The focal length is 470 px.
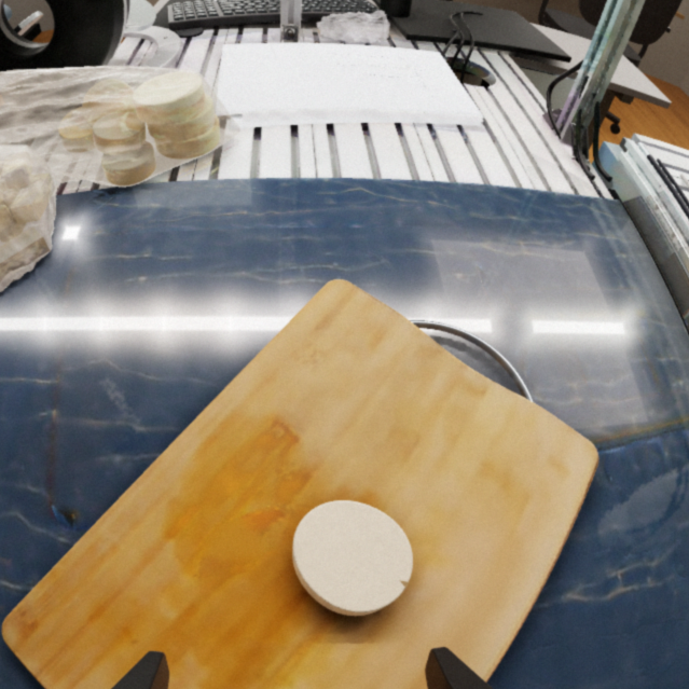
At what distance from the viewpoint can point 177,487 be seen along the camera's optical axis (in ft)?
0.82

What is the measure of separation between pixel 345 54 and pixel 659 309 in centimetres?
51.5

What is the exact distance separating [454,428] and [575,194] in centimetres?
34.8

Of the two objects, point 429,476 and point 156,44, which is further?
point 156,44

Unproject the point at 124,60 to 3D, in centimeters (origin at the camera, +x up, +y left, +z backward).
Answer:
(42.4, 31.2, -55.2)

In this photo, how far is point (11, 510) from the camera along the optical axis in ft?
0.78

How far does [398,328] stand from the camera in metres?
0.33

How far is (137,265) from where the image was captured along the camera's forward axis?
0.35m

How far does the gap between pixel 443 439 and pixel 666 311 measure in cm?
30.6

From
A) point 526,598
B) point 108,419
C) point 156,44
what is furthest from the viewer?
point 156,44

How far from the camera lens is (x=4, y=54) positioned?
378 millimetres

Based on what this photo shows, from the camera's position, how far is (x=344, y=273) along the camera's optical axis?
37.0 centimetres

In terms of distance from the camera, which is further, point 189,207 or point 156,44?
point 156,44

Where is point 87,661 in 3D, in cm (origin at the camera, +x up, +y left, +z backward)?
(-17.5, 13.3, -18.7)

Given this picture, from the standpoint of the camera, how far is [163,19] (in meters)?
0.68

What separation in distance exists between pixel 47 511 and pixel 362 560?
0.20 meters

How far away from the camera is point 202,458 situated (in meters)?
0.26
